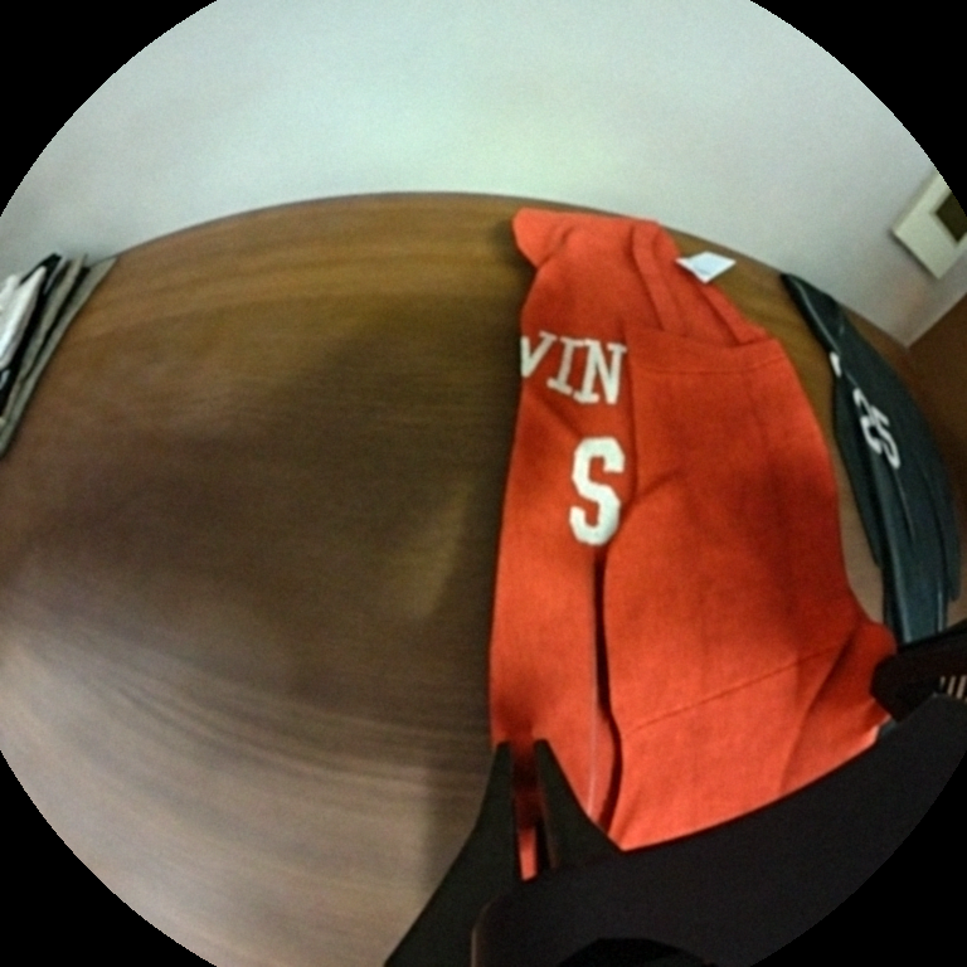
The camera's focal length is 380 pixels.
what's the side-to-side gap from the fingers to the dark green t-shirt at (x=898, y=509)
Around 344 millimeters to the right.
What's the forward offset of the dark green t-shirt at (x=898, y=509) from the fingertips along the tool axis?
Around 104 millimeters forward.
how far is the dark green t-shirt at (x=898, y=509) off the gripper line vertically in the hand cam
Looks like 24 millimeters up.
